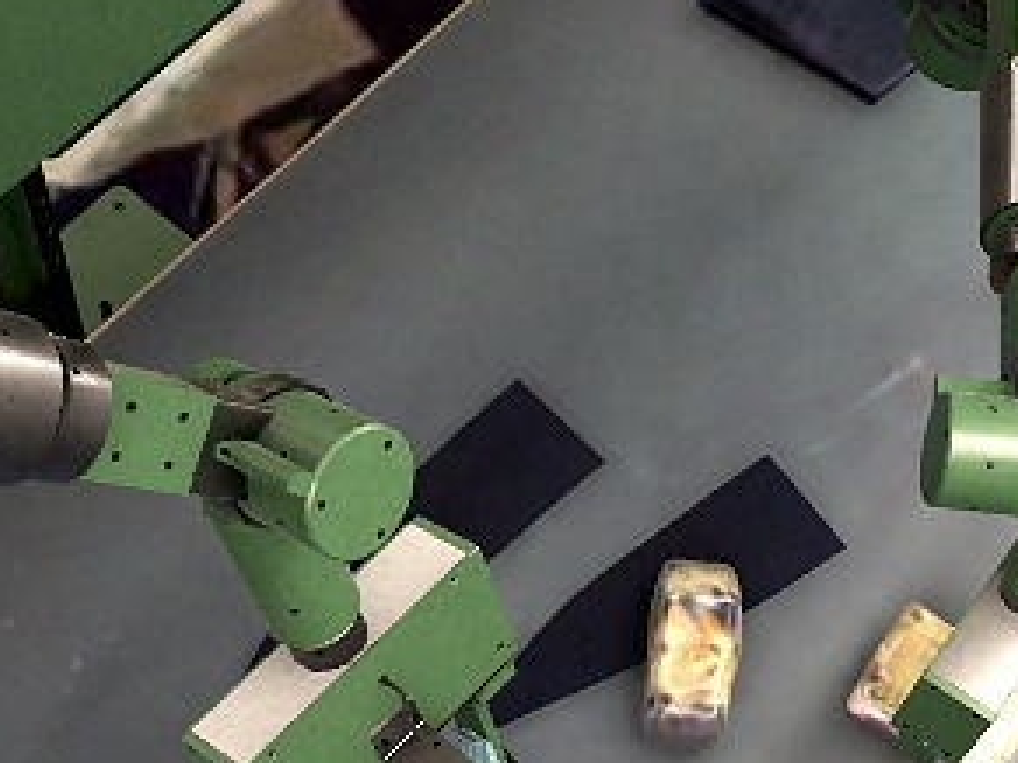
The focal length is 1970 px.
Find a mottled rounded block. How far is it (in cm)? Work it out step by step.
Location: (687, 694)
Edges: (647, 651), (737, 656)
Size in the image = sqrt((737 - 647)**2 + (656 - 651)**2) = 90 px
True size ~ 5.2 cm
Depth = focal length * true size / size in the image = 1970 * 5.2 / 90 = 113.8 cm
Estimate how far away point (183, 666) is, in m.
1.196
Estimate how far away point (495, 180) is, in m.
1.337
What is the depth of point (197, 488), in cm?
72.4
